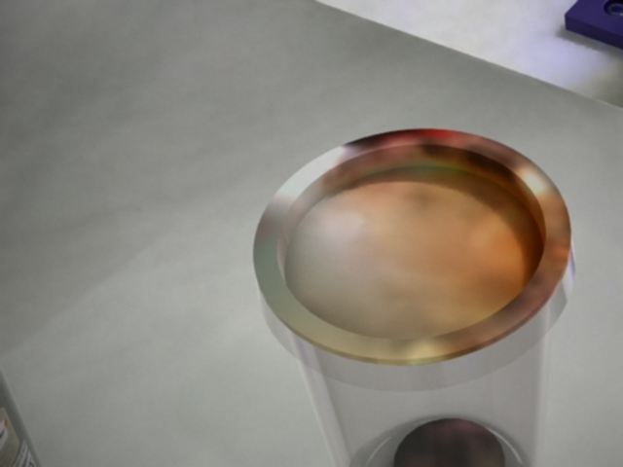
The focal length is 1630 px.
* **lens-to-surface at 333,160 distance (inches):** 21.3
* **the clear plastic tub at 458,414 depth from viewpoint (inches):** 20.0
* **camera-to-surface at 311,204 distance (inches):** 21.2
* **farther from camera (the surface at 195,338 vs the surface at 522,183):** surface at 195,338
* **front-most of the surface at 204,315, the surface at 374,233:** surface at 374,233
* **distance camera to the surface at 587,402 (inches):** 24.7
